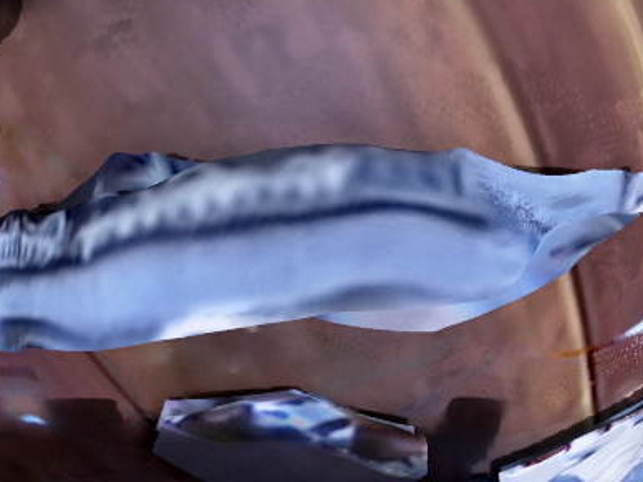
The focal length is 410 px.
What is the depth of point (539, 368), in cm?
11.6
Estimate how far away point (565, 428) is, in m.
0.124
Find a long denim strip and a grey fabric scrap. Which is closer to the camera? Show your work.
Long denim strip: pixel (449, 209), depth ≈ 6.1 cm
Grey fabric scrap: pixel (241, 456), depth ≈ 11.1 cm
Compare the depths: 6.1 < 11.1
Closer: long denim strip
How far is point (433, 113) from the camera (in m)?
0.097
